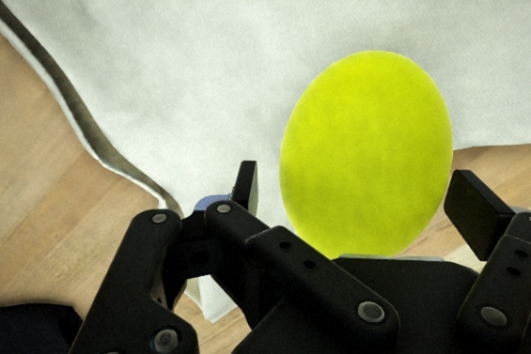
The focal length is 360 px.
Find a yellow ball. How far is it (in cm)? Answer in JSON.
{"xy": [368, 157], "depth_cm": 11.6}
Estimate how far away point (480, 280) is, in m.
0.082
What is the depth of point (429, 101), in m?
0.117
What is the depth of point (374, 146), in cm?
11.4
